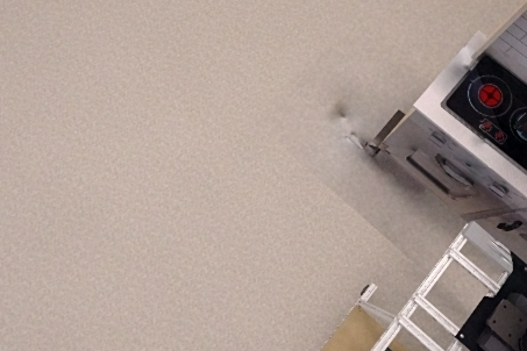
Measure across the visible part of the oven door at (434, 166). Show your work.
Actual size ≈ 33.1 cm
Edge pixels: (393, 132), (486, 209)
Apparent size = √((486 − 393)² + (209 − 132)²) = 121 px
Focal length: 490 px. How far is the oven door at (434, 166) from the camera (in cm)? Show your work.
Depth = focal length × actual size / apparent size = 490 × 33.1 / 121 = 134.0 cm
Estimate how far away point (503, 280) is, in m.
1.141
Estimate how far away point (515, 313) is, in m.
1.037
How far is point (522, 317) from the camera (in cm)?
103.5
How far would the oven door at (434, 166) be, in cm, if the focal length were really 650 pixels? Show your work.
Depth = focal length × actual size / apparent size = 650 × 33.1 / 121 = 177.8 cm
